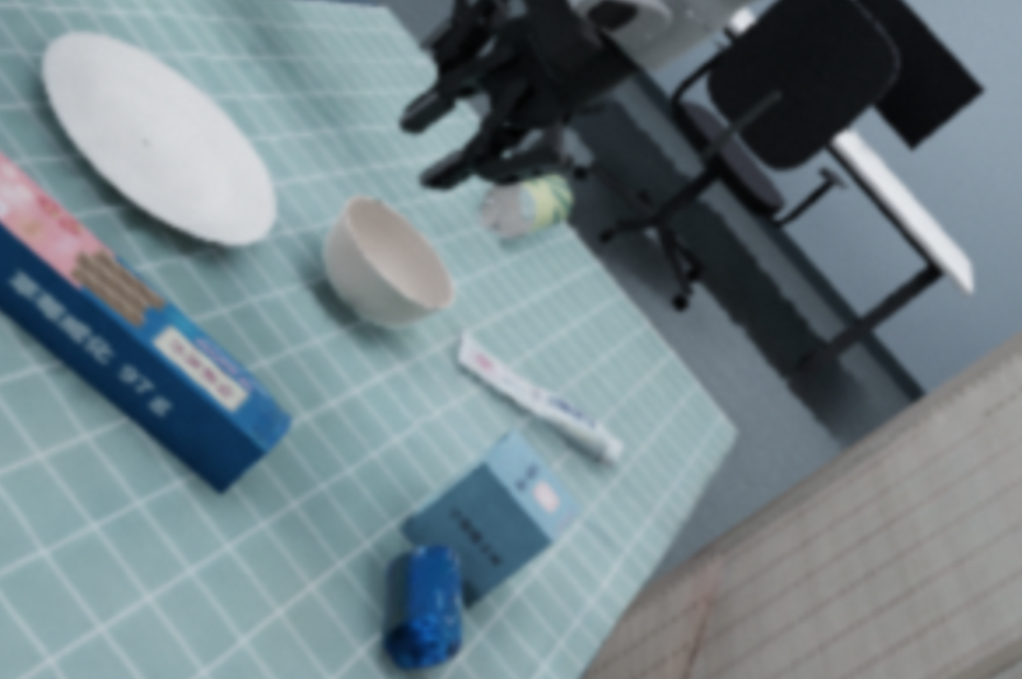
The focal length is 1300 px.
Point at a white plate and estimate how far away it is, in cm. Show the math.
Location: (204, 166)
Edge pixels: (58, 38), (258, 239)
Size in the image = √((258 - 58)² + (239 - 38)²) = 284 px
True size ≈ 20.5 cm
Depth = focal length × true size / size in the image = 1300 × 20.5 / 284 = 93.8 cm
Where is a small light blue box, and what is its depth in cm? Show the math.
Location: (505, 481)
Edge pixels: (455, 474), (526, 563)
Size in the image = √((526 - 455)² + (563 - 474)²) = 114 px
True size ≈ 7.5 cm
Depth = focal length × true size / size in the image = 1300 × 7.5 / 114 = 85.5 cm
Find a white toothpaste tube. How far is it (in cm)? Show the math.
Location: (589, 432)
Edge pixels: (458, 340), (606, 451)
Size in the image = √((606 - 458)² + (451 - 340)²) = 185 px
True size ≈ 16.9 cm
Depth = focal length × true size / size in the image = 1300 × 16.9 / 185 = 118.8 cm
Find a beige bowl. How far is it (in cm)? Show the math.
Location: (397, 295)
Edge pixels: (334, 220), (430, 316)
Size in the image = √((430 - 334)² + (316 - 220)²) = 136 px
True size ≈ 10.5 cm
Depth = focal length × true size / size in the image = 1300 × 10.5 / 136 = 100.4 cm
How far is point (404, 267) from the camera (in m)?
1.095
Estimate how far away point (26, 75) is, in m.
0.912
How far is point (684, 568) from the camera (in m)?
1.756
